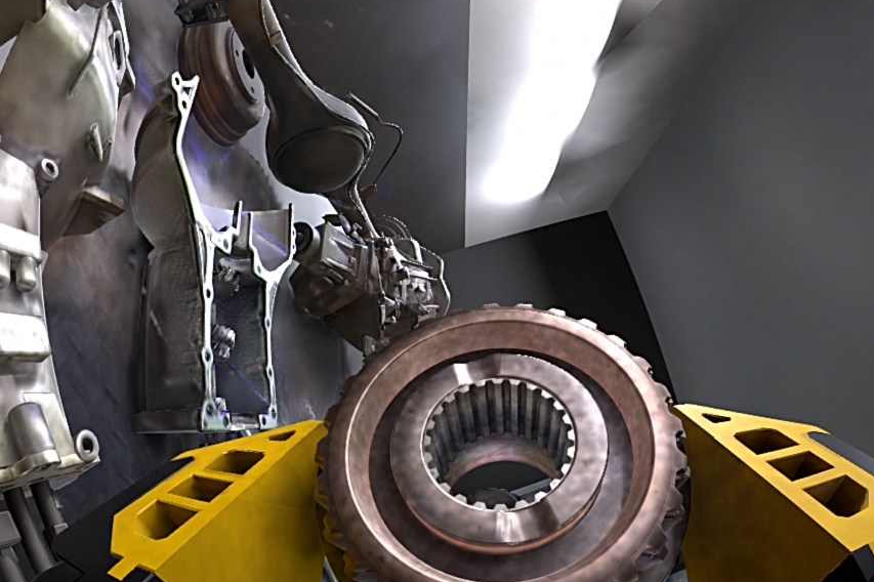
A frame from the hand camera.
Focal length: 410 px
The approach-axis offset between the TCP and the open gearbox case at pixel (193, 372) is 13.5 cm.
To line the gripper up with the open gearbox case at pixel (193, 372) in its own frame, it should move 23.0 cm to the left and 9.7 cm down.
